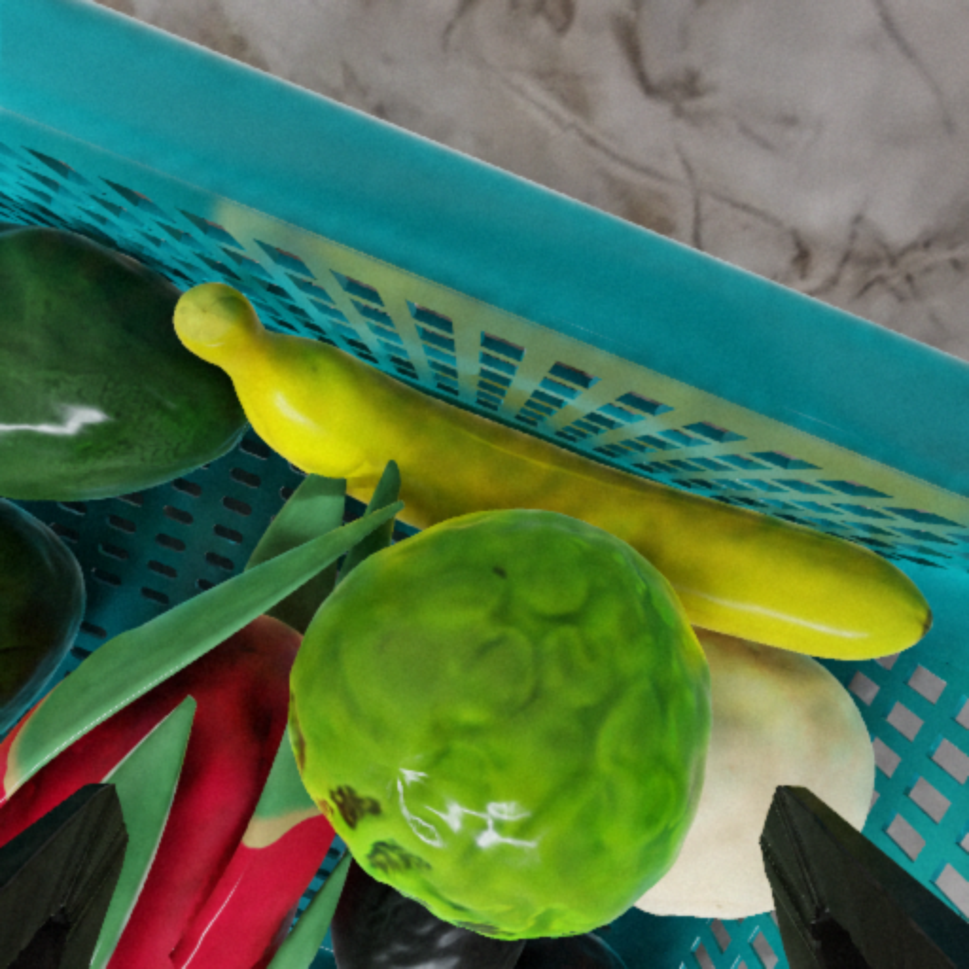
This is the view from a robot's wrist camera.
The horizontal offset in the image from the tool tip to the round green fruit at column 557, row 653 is sixteen millimetres right.
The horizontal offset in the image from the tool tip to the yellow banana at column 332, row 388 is twenty-five millimetres left.
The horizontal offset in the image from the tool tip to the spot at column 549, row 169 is twenty-five millimetres right.
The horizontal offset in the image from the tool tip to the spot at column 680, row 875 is forty-seven millimetres right.
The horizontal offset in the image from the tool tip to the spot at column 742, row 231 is seventy-four millimetres right.
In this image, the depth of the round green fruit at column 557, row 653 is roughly ninety-one millimetres.
